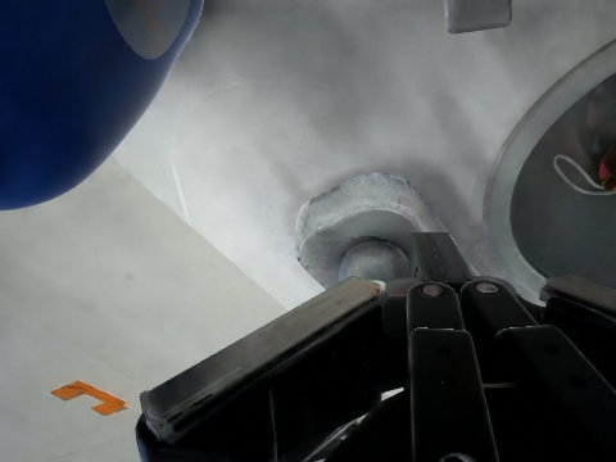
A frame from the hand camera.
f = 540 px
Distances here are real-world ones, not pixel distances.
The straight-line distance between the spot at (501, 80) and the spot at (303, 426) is 0.136 m.
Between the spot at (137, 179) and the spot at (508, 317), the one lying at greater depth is the spot at (137, 179).
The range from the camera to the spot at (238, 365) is 0.096 m.
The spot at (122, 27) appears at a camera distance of 0.115 m.
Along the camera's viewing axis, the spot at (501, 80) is 0.185 m out.
